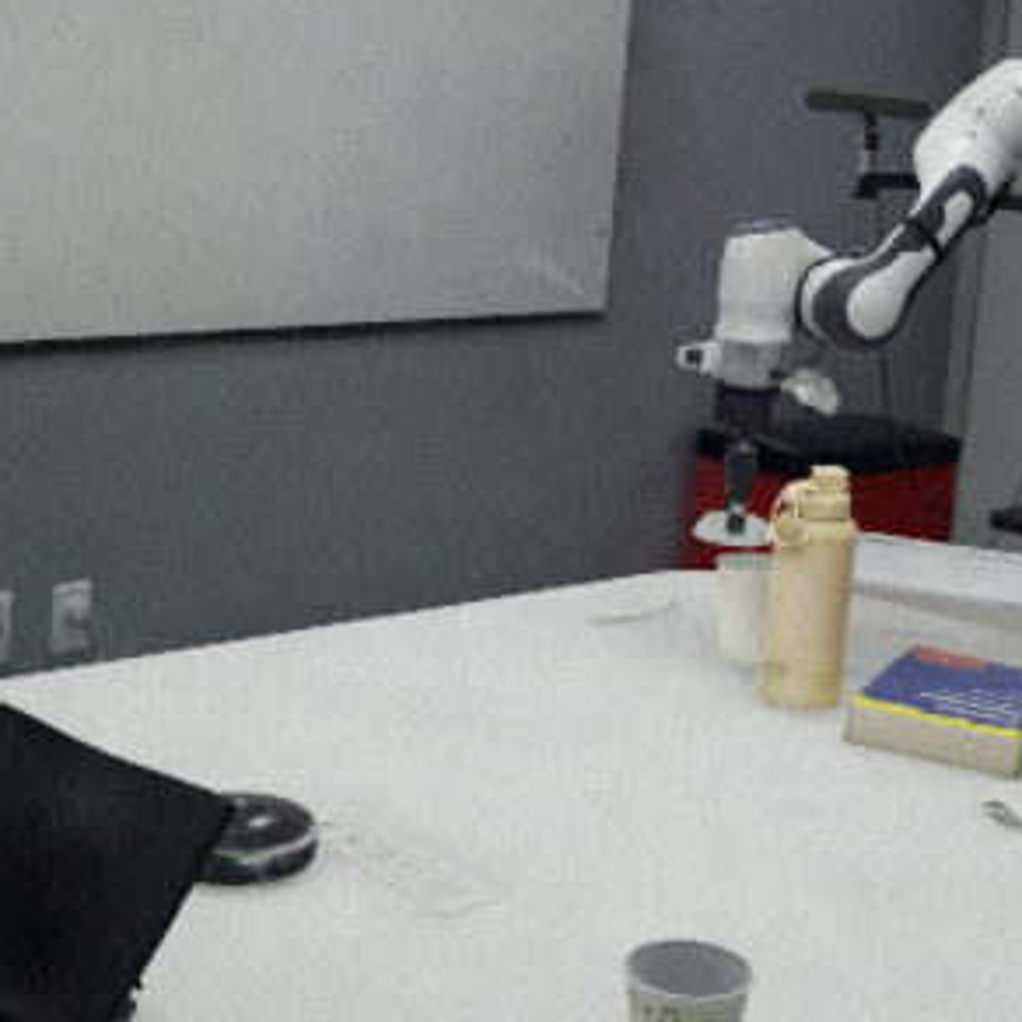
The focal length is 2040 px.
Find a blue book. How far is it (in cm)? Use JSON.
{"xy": [981, 715], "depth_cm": 212.1}
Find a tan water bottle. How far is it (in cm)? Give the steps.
Location: (799, 645)
Edge pixels: (797, 710), (816, 518)
Size in the image = √((816 - 797)² + (710 - 518)²) = 193 px
Real size ≈ 21.1 cm
Distance = focal length · real size / size in the image = 2040 · 21.1 / 193 = 223.0 cm
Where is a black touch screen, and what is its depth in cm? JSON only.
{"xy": [68, 939], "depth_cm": 134.3}
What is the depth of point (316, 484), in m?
3.557
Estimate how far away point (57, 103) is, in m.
3.082
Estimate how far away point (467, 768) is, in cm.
196.8
